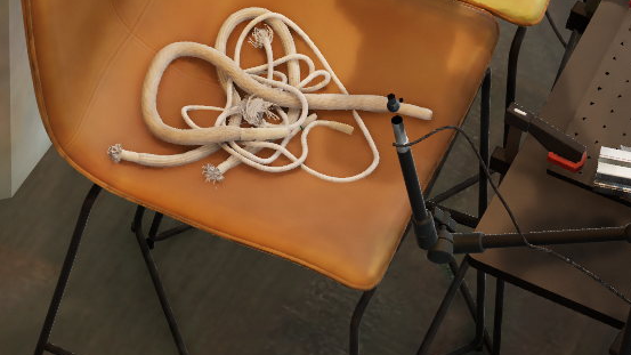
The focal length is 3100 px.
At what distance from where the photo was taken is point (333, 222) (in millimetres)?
3665

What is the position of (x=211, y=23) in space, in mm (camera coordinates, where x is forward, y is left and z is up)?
(3854, 129, 192)

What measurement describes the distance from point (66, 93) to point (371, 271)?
16.41 inches

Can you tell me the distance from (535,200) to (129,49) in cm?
55.0

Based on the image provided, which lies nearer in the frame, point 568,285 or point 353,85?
point 568,285

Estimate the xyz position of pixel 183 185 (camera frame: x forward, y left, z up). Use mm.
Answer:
(3681, 157, -9)

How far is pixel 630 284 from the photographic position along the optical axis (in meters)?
3.54

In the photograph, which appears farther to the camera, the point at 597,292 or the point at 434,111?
the point at 434,111

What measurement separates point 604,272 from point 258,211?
421mm

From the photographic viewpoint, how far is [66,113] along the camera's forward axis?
144.02 inches

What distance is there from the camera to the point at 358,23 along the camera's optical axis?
3.85m

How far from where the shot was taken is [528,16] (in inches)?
151.90

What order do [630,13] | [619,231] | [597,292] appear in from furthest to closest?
[630,13] → [597,292] → [619,231]

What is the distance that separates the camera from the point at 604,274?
354.3cm

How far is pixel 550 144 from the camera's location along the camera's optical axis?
3615mm

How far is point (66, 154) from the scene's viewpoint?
367.0 centimetres

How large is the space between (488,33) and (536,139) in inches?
10.22
